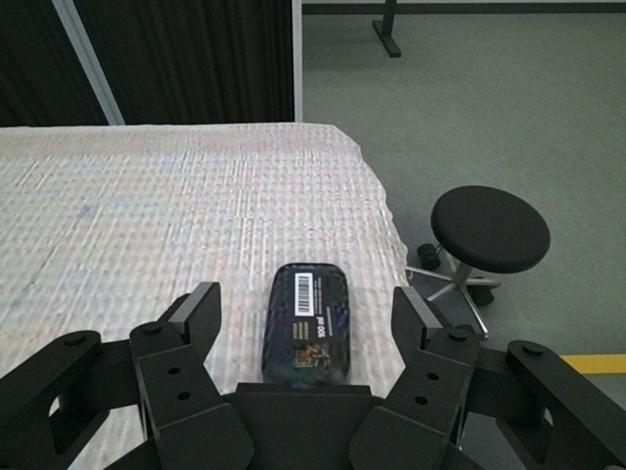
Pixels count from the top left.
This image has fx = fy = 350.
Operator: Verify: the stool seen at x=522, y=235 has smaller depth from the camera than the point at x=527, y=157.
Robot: Yes.
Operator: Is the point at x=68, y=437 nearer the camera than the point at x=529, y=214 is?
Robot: Yes.
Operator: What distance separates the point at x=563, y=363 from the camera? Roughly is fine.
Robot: 9 cm.
